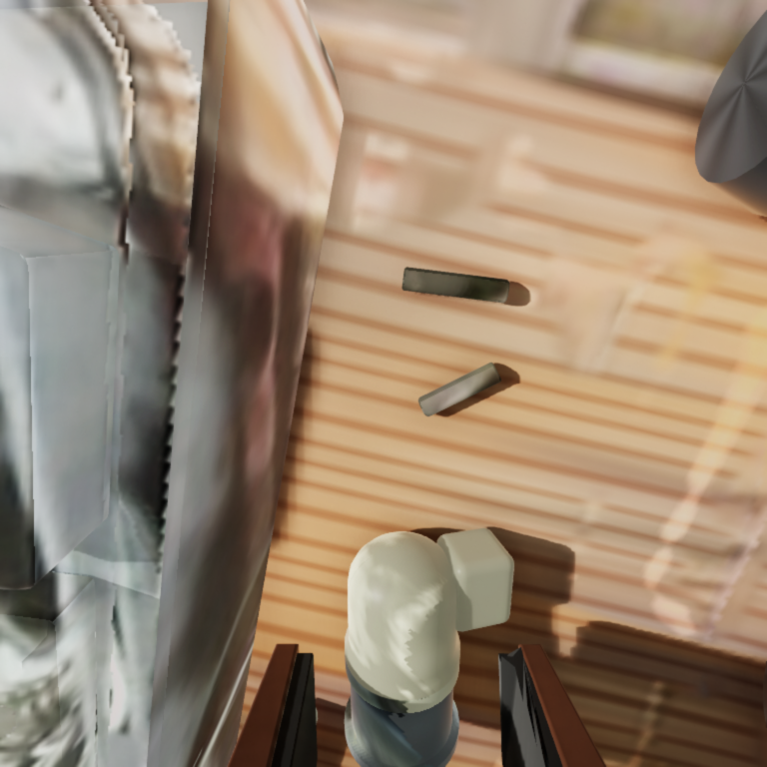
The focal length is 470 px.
sideways move to the point at 116,749 - 76 mm left
finger-to-point at 145,250 gap - 98 mm
end effector centering move for the point at 73,713 - 76 mm left, 17 mm down
Up/down (gripper camera) from the gripper axis to the point at 116,749 - Down
the point at 116,749 depth along approach from the gripper tips - 26 mm
fingers to the point at 73,713 forward along the tool axis - 14 mm
